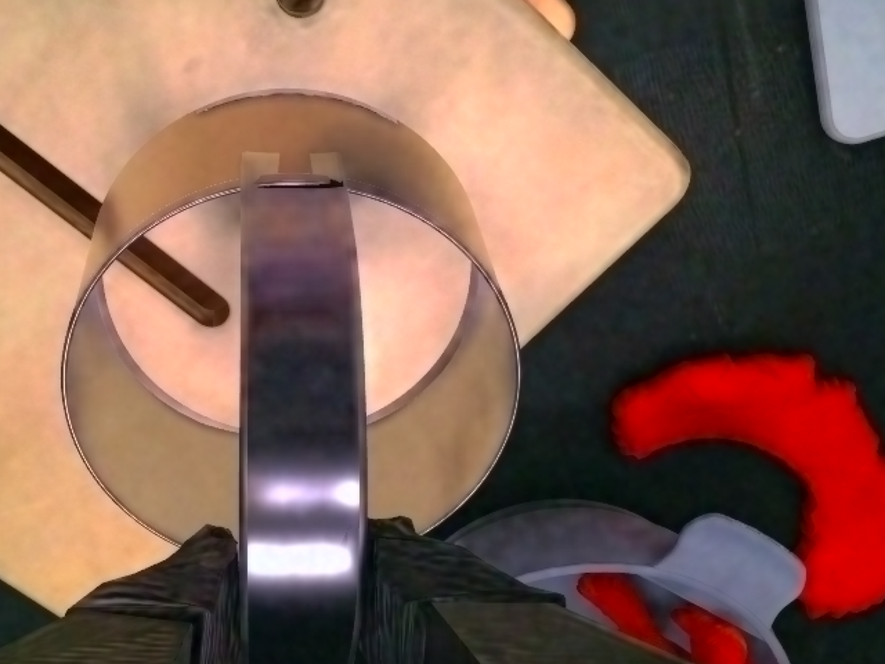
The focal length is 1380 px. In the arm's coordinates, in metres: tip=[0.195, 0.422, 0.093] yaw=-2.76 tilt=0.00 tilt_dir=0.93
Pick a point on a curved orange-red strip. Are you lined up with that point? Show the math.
Curved orange-red strip: at (877, 491)
Spot straight below the gripper: (289, 199)
Gap right in the image ≈ 0.173 m
Gap up in the image ≈ -0.122 m
Image right, in the arm's axes = (cos(yaw), sin(yaw)) = (cos(-2.76), sin(-2.76)) = (-0.928, -0.372)
Image up, in the arm's axes = (-sin(yaw), cos(yaw)) = (0.372, -0.928)
Move = gap right * image right + gap up * image up = 0.173 * (-0.928, -0.372) + (-0.122) * (0.372, -0.928) = (-0.206, 0.049) m
New position = tip + move = (0.195, 0.422) + (-0.206, 0.049) = (-0.011, 0.471) m
Length of the move = sqrt((-0.206)^2 + 0.049^2) = 0.212 m
Lined up (within 0.02 m)? 0.212 >= 0.02, so no
